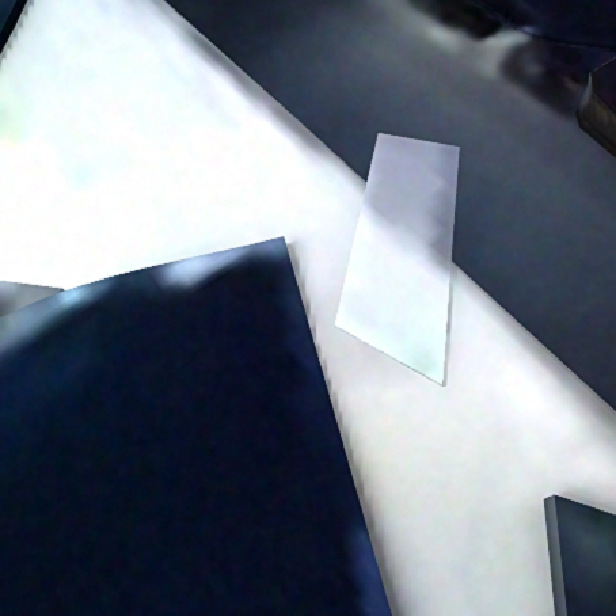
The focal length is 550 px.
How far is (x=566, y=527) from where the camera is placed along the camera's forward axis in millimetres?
104

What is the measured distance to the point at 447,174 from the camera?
14.9cm

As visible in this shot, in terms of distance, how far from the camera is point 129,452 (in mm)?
123

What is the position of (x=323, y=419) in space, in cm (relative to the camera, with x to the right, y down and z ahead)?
(0.3, 2.5, 12.3)

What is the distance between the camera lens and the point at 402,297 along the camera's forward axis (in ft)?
0.443

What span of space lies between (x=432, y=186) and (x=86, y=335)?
98 mm

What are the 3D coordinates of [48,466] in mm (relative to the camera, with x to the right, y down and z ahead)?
(-59, 36, 124)

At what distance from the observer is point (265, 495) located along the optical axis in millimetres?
114

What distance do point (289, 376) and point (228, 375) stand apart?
14 millimetres

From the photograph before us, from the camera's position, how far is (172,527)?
11.3 cm

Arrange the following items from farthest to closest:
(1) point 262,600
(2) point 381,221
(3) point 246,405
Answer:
1. (2) point 381,221
2. (3) point 246,405
3. (1) point 262,600

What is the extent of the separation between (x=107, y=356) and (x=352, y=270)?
0.210 ft

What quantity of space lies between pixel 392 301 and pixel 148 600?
0.272 ft

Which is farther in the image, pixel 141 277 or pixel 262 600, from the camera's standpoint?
pixel 141 277

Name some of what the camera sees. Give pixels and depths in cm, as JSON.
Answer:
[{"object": "white paper slip", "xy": [418, 257], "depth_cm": 13.9}]

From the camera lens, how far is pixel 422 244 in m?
0.141

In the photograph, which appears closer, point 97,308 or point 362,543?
point 362,543

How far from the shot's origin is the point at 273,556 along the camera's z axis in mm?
108
